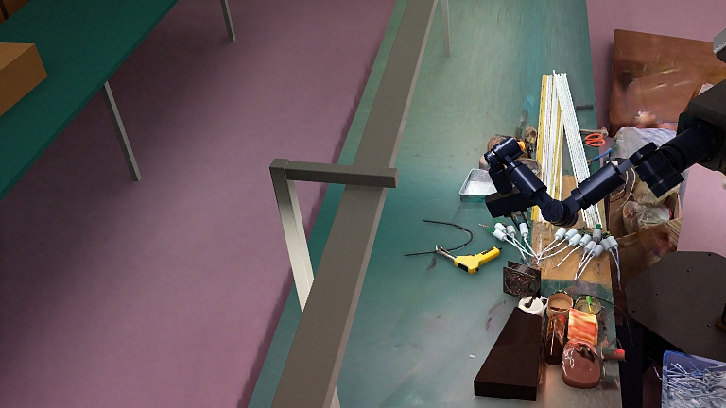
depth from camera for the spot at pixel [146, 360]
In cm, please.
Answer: 361 centimetres.
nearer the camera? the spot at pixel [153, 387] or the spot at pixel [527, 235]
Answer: The spot at pixel [527, 235].
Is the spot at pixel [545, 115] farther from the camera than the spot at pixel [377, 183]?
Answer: Yep.
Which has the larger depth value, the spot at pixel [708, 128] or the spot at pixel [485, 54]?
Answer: The spot at pixel [485, 54].
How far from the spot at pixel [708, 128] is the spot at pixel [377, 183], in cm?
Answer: 147 centimetres.
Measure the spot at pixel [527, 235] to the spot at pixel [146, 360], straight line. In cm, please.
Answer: 192 centimetres.
